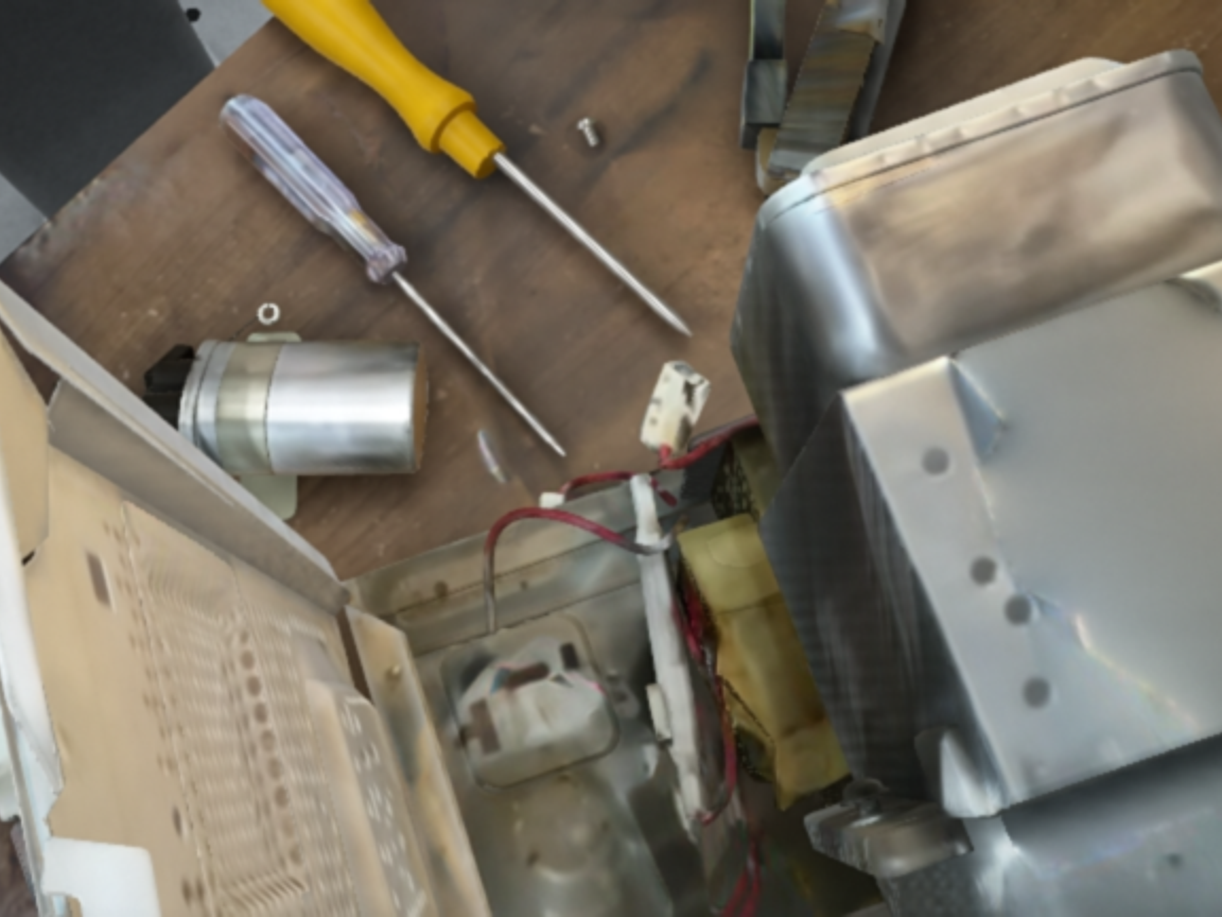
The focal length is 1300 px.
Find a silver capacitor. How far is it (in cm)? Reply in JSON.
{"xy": [274, 414], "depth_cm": 40.7}
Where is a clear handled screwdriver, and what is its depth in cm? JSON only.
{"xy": [298, 177], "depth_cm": 45.7}
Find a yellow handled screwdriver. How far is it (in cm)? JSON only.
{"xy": [440, 107], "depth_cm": 45.2}
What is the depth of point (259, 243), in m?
0.47
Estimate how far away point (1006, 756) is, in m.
0.17
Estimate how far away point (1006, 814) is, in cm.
17.9
